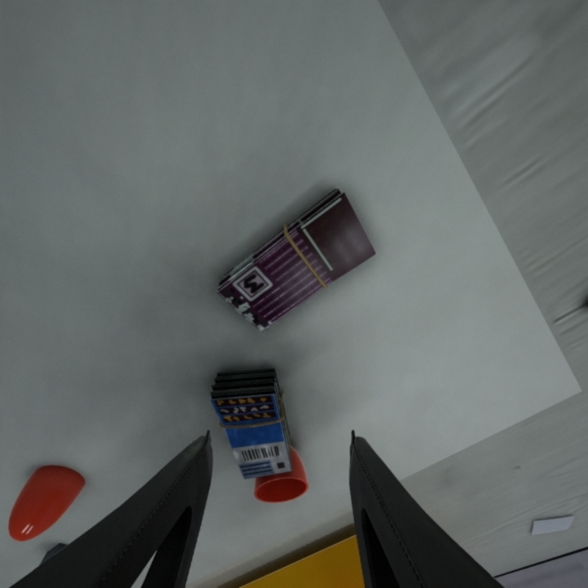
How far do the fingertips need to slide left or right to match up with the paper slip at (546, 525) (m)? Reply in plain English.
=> I need to move sideways to line up with the paper slip at (546, 525), and the move is 0.203 metres to the right.
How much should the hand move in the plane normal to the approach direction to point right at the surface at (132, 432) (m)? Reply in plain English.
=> The alignment correction needed for the surface at (132, 432) in the gripper's frame is 0.080 metres to the left and 0.032 metres down.
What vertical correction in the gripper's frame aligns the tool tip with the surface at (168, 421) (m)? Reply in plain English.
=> For the arm to point straight at the surface at (168, 421), its up/down shift in the gripper's frame is 0.025 metres down.
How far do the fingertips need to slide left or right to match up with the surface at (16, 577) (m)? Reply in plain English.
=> I need to move sideways to line up with the surface at (16, 577), and the move is 0.204 metres to the left.
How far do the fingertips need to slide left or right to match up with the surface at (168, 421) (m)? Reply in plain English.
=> I need to move sideways to line up with the surface at (168, 421), and the move is 0.060 metres to the left.
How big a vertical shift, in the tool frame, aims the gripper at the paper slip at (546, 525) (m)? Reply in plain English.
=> Viewed through the wrist-mounted camera, the paper slip at (546, 525) is displaced vertically from the gripper's boresight by 0.157 metres down.
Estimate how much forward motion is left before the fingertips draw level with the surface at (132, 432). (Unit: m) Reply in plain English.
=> The forward distance from the fingertips along the gripper's axis to the surface at (132, 432) is 0.040 metres.
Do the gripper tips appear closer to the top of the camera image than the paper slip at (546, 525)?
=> Yes.
